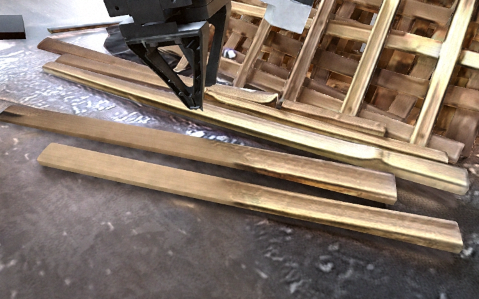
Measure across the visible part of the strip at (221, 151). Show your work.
Actual size ≈ 41.0 cm
Opposite edges: (8, 106), (396, 189)
Apparent size = sqrt((396 - 8)^2 + (189 - 106)^2) = 397 px
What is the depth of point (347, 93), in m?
0.399
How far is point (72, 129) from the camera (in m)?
0.331
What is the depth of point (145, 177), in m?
0.277
